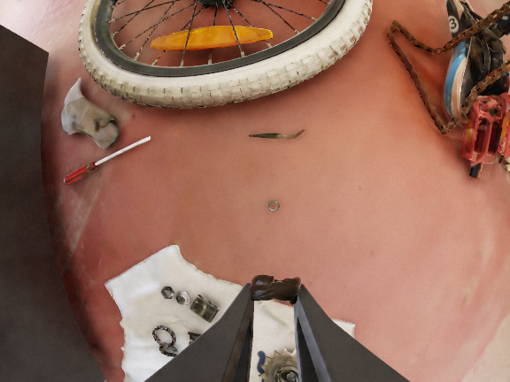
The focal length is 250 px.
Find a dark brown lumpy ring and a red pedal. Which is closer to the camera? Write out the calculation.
Dark brown lumpy ring: at (264, 286), depth ≈ 9.1 cm
Red pedal: at (479, 147), depth ≈ 22.2 cm
Compare the depths: 9.1 < 22.2
Closer: dark brown lumpy ring
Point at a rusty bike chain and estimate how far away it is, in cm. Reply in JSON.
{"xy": [454, 41], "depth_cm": 18.2}
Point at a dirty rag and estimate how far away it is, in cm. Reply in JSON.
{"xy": [84, 120], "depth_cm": 20.4}
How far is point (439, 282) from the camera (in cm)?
26.6
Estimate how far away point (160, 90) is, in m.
0.186
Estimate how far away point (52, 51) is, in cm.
21.9
